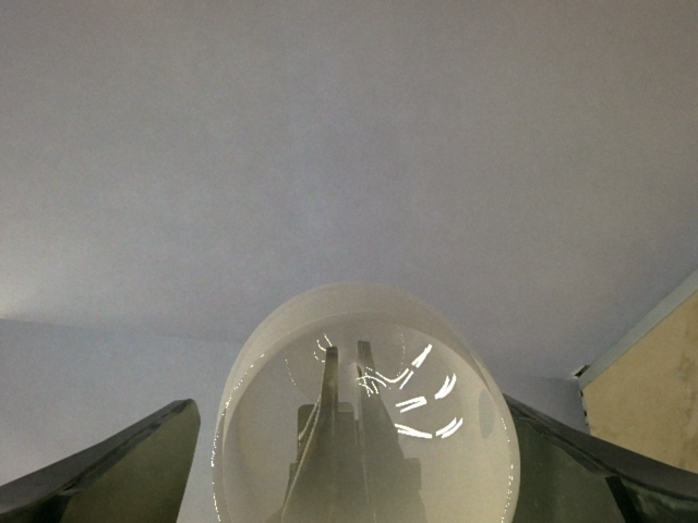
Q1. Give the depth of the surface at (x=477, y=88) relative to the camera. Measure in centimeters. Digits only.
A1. 36.1

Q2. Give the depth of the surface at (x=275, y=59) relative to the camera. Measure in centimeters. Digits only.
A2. 35.9

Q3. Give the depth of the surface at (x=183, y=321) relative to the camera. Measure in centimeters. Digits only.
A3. 74.9

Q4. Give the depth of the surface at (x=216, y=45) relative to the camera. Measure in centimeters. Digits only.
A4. 35.5

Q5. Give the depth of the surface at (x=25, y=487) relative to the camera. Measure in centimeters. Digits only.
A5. 8.1

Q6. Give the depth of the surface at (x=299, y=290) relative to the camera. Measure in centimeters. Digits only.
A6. 63.0

